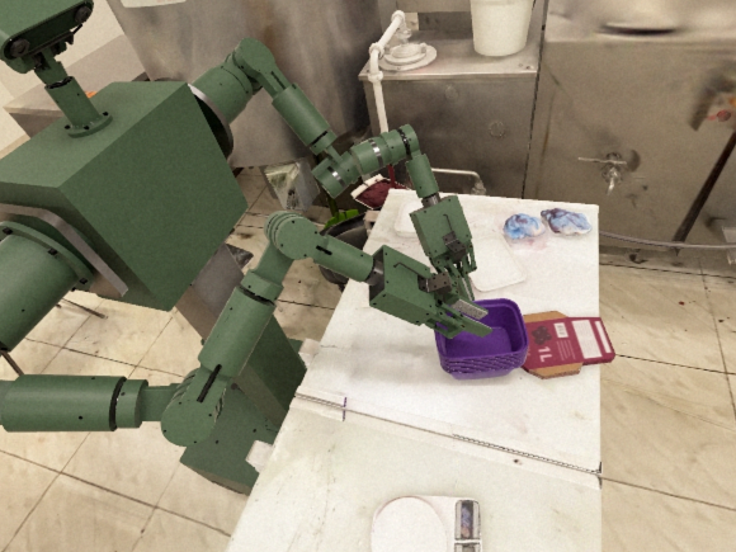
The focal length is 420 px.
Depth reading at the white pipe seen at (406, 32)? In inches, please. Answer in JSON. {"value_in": 61.3}
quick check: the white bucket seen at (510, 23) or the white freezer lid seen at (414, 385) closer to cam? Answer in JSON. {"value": "white freezer lid"}
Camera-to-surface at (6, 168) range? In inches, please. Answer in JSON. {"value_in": 24.9}
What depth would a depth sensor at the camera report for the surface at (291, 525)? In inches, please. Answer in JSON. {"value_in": 29.6}
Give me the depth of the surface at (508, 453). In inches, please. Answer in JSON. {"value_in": 29.9}
